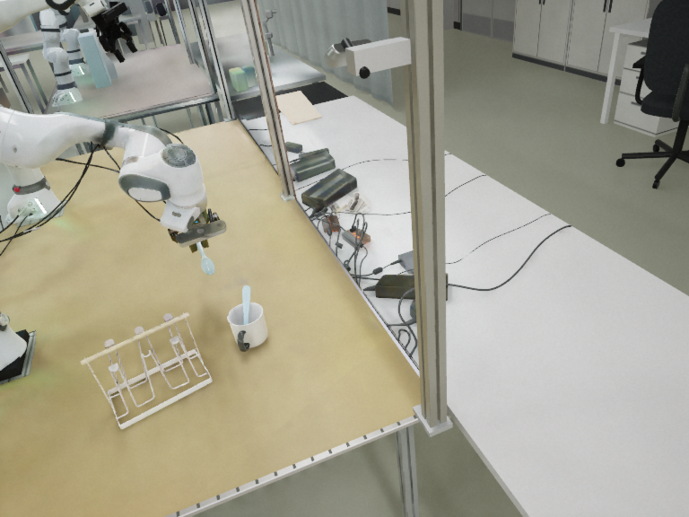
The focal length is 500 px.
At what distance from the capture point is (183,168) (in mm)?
1079

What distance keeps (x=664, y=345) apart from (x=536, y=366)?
309 millimetres

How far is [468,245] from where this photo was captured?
1641mm

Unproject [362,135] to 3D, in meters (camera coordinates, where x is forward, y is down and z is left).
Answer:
(2.585, -0.632, -0.094)

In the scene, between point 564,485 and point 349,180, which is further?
point 349,180

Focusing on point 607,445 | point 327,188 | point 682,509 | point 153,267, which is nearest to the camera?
point 682,509

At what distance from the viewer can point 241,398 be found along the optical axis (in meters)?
1.19

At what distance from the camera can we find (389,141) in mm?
2470

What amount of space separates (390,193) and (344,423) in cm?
111.7

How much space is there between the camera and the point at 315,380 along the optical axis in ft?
3.98

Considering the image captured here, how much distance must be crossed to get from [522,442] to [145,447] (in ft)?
2.64

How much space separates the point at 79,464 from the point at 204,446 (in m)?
0.27

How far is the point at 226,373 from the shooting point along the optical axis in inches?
49.83

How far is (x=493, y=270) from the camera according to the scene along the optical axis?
4.969ft

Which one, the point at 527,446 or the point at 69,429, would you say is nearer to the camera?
the point at 527,446

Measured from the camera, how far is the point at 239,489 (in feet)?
3.28

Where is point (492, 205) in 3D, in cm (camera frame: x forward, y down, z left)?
(183.8, -19.5, -54.1)
